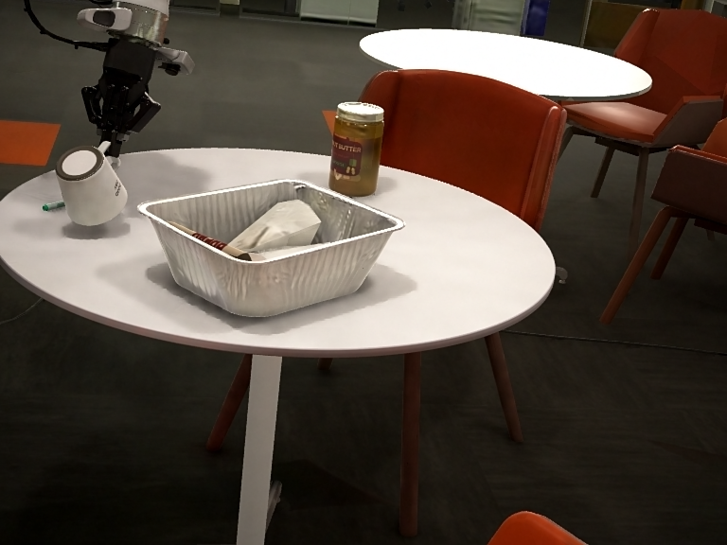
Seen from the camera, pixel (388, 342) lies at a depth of 1.49 meters.
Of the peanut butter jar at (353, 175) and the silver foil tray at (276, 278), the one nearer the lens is the silver foil tray.
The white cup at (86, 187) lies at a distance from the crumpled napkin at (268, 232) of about 0.27 meters.
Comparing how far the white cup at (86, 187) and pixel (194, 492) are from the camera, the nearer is the white cup at (86, 187).
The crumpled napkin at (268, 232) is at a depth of 1.69 meters.
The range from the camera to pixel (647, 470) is 2.76 meters.
